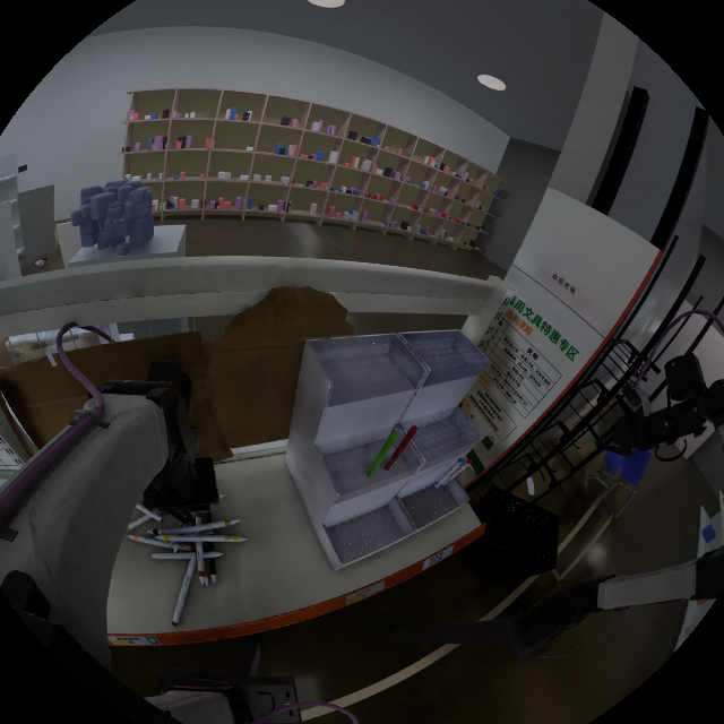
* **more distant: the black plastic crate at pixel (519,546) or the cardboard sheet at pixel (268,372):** the black plastic crate
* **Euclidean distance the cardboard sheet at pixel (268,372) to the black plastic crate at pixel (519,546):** 180.8 centimetres
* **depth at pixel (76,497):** 6.4 centimetres
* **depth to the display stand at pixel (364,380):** 34.8 centimetres
